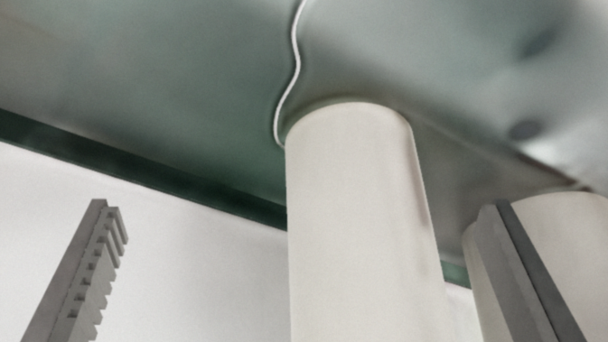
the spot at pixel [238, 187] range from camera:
1.28 m
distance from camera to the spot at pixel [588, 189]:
1.33 m
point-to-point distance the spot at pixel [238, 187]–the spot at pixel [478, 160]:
0.60 m
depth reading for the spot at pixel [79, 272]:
0.11 m
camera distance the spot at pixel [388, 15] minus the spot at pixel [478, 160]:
-0.36 m
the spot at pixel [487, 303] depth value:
1.35 m
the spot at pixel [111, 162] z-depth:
1.10 m
